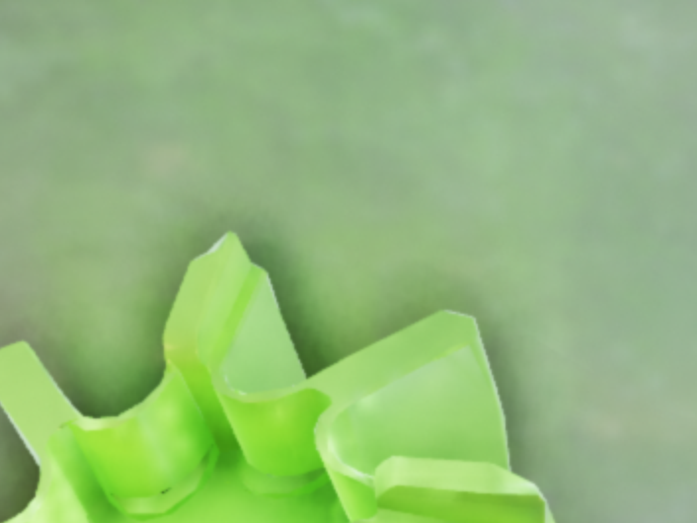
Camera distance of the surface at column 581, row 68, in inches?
Roughly 5.5 inches from the viewpoint.
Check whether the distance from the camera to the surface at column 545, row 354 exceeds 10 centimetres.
yes
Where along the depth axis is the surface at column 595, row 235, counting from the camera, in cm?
The camera is 15.5 centimetres from the surface at column 595, row 235.
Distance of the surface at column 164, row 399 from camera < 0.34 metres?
yes
